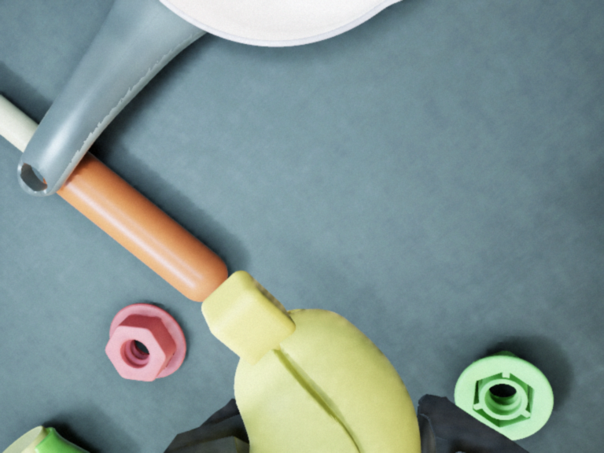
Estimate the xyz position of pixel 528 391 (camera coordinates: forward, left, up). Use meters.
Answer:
(0.266, -0.084, -0.061)

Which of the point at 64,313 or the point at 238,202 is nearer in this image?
the point at 238,202

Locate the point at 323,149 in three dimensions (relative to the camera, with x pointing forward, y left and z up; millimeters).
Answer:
(261, -8, 28)

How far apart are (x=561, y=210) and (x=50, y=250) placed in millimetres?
203

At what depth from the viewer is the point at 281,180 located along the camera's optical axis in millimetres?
269

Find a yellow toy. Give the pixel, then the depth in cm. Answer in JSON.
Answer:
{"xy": [288, 367], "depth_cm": 10.7}

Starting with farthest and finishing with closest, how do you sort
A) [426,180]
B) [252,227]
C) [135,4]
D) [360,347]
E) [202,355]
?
[202,355] → [252,227] → [426,180] → [135,4] → [360,347]

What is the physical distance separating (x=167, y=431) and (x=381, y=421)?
0.228m

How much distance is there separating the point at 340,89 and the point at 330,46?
1.5 cm

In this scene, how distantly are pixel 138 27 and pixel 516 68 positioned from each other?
125mm

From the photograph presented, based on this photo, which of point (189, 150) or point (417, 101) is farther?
point (189, 150)

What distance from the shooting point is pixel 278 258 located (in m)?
0.279

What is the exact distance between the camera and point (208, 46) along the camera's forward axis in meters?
0.260

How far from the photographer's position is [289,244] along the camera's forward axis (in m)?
0.276

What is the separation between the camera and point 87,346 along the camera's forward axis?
1.029 feet

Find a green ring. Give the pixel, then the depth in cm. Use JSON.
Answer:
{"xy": [532, 406], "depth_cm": 25.8}

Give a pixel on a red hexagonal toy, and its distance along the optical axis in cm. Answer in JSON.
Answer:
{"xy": [127, 328], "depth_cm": 28.9}

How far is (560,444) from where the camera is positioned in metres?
0.274

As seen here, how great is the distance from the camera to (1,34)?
27.8 cm

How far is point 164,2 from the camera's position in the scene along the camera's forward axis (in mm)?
230
